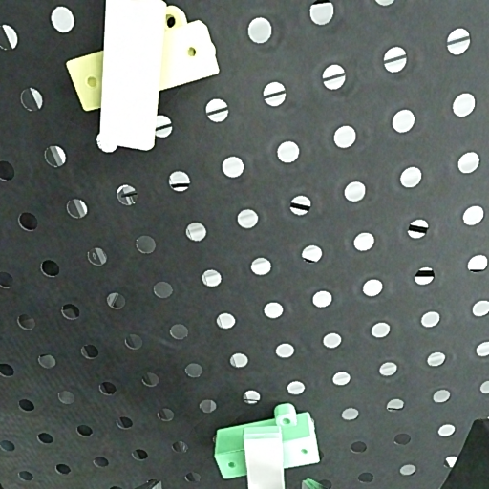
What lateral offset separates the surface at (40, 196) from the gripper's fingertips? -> 5.6 cm left
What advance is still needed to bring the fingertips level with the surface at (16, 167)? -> roughly 2.3 cm
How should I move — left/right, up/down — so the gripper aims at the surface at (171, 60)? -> 1.3 cm left, 12.9 cm up
